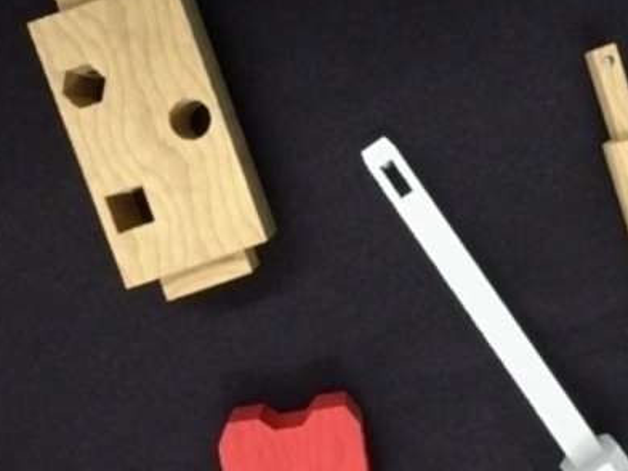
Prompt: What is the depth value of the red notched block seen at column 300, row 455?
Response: 0.277 metres.

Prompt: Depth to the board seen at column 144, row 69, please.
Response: 0.246 metres.

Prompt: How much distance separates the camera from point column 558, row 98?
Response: 0.263 metres.

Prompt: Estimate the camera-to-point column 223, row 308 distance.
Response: 0.288 metres.

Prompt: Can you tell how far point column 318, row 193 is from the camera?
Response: 0.277 metres.

